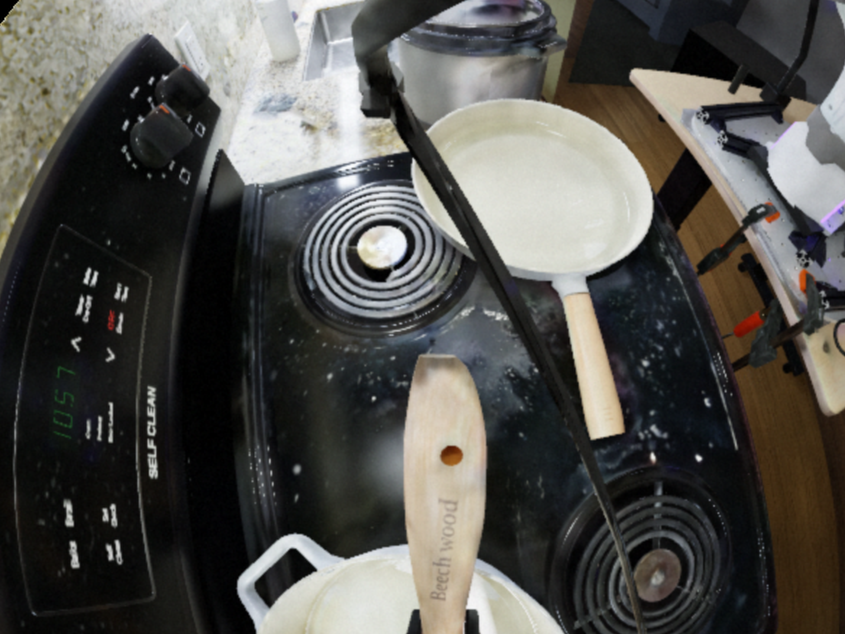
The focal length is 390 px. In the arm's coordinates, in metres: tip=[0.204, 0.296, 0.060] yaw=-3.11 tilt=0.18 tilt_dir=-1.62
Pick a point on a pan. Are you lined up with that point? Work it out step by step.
Pan: pixel (573, 222)
Spot straight below the gripper: (448, 563)
Error right in the image ≈ 0.145 m
Error up in the image ≈ 0.358 m
Image right, in the arm's axes = (cos(yaw), sin(yaw)) = (cos(-3.11), sin(-3.11)) = (-1.000, -0.032)
Image up, in the arm's axes = (-sin(yaw), cos(yaw)) = (0.032, -1.000)
Move = error right × image right + error up × image up = 0.145 × (-1.000, -0.032) + 0.358 × (0.032, -1.000) = (-0.134, -0.363) m
Goal = tip + move = (0.204, 0.296) + (-0.134, -0.363) = (0.070, -0.067) m
Length of the move = √((-0.134)² + (-0.363)²) = 0.387 m
Lined up (within 0.02 m)? 0.387 ≥ 0.02, so no
